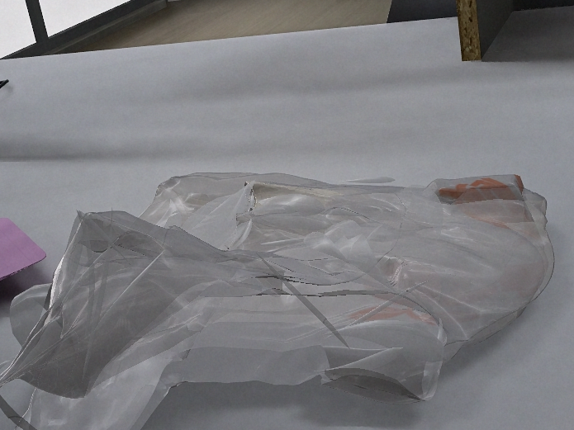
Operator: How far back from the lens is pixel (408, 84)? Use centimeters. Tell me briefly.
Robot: In this image, the depth of pixel (408, 84) is roughly 74.7 centimeters.
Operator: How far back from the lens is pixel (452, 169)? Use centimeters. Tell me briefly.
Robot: In this image, the depth of pixel (452, 169) is roughly 56.1 centimeters.
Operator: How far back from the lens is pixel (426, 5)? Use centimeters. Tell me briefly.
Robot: In this image, the depth of pixel (426, 5) is roughly 95.5 centimeters.
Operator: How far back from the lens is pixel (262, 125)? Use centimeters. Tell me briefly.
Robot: In this image, the depth of pixel (262, 125) is roughly 71.0 centimeters.
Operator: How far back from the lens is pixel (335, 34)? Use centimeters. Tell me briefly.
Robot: In this image, the depth of pixel (335, 34) is roughly 96.8 centimeters.
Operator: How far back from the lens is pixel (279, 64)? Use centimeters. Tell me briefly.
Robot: In this image, the depth of pixel (279, 64) is roughly 88.5 centimeters.
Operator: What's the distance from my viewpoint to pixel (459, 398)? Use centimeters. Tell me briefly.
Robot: Relative to the camera, pixel (459, 398) sits at a depth of 34.7 centimeters.
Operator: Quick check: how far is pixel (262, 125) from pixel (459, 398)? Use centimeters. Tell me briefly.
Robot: Pixel (262, 125) and pixel (459, 398) sit about 39.4 centimeters from each other.
